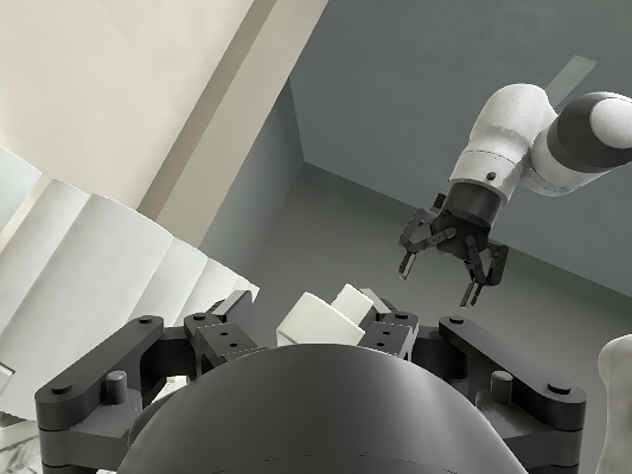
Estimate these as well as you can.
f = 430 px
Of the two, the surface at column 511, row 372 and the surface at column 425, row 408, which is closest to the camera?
surface at column 425, row 408
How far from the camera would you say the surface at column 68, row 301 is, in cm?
29.9
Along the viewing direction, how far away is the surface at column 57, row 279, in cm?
30.3
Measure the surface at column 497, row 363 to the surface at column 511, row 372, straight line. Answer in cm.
0.6
